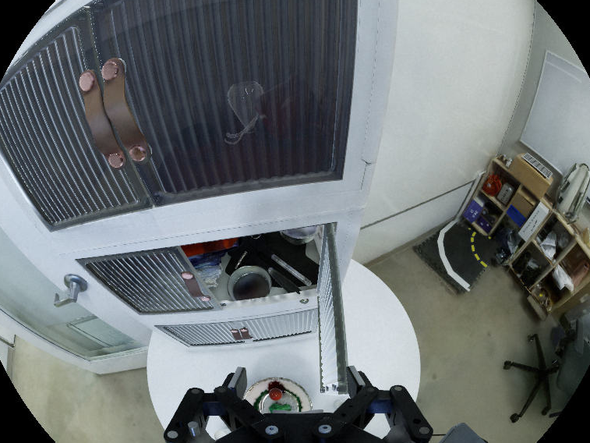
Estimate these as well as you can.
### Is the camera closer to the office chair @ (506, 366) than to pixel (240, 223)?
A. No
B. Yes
A.

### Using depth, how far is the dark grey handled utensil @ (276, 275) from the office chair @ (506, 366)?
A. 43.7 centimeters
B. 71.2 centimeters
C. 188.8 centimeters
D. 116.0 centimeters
C.

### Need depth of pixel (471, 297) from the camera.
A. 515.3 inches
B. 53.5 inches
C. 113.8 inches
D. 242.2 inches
B.

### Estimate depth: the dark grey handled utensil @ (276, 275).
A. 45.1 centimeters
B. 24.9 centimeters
A.

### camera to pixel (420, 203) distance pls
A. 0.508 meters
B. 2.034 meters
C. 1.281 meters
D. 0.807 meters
C.

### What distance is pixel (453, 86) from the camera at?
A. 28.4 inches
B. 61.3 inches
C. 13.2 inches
A.

